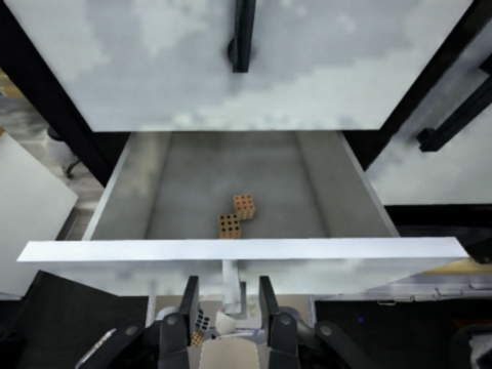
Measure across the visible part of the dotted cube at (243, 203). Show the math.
Physical span ≈ 3.9 cm
Endpoints: (242, 194), (245, 219)
Apparent span = √((245 − 242)² + (219 − 194)²) = 25 px
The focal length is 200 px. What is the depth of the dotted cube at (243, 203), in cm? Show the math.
Depth = focal length × physical span / apparent span = 200 × 3.9 / 25 = 31.2 cm
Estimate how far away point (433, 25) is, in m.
0.149
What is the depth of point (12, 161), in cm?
125.9
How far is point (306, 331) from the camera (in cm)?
10.2
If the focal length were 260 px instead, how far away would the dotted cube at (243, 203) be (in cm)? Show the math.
Depth = focal length × physical span / apparent span = 260 × 3.9 / 25 = 40.6 cm
